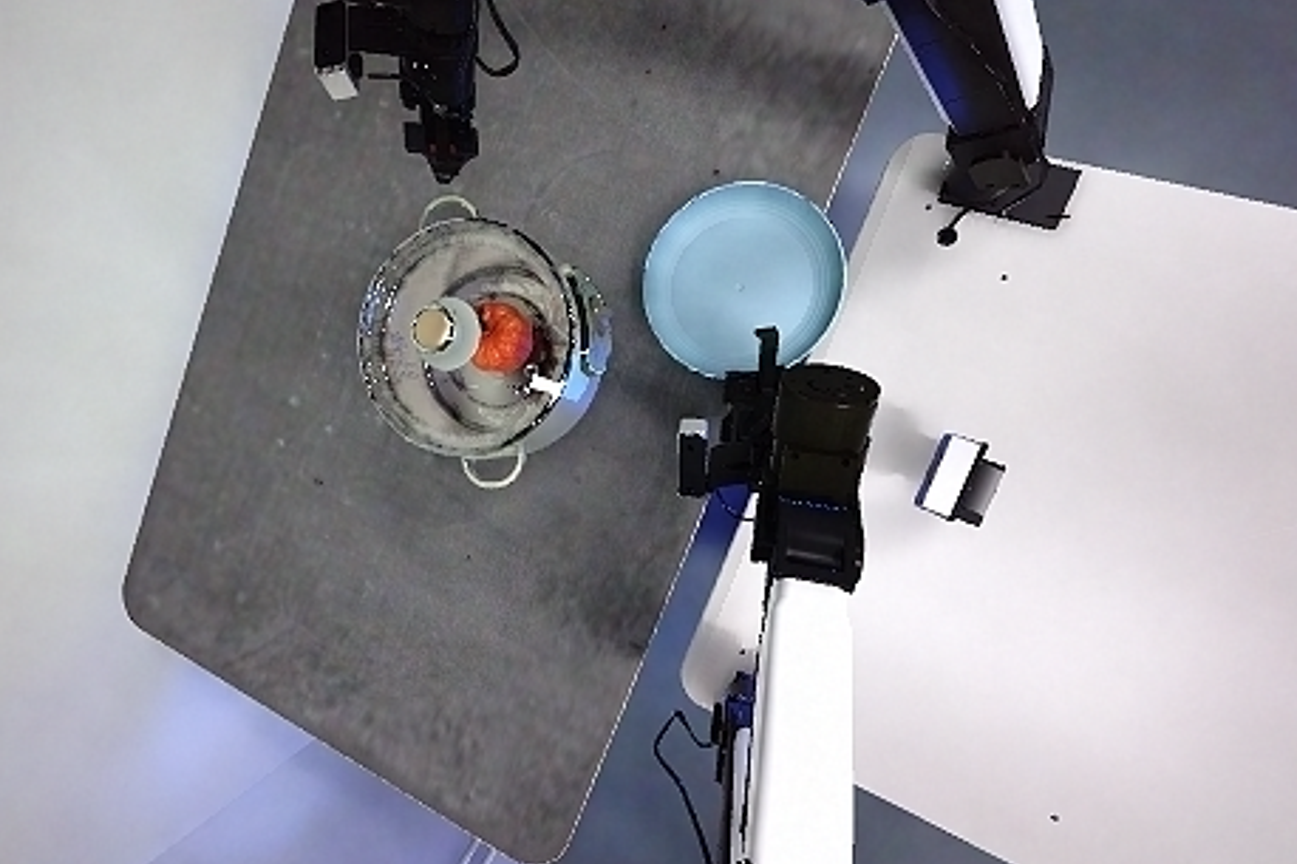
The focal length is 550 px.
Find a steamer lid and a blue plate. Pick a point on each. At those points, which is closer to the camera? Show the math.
Steamer lid: at (502, 313), depth ≈ 52.0 cm
Blue plate: at (749, 236), depth ≈ 57.3 cm
Depths: 52.0 < 57.3
Answer: steamer lid
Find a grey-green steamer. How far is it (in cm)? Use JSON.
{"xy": [596, 324], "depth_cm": 55.9}
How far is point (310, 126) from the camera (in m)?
0.760
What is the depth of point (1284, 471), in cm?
49.7
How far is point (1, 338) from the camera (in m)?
0.611
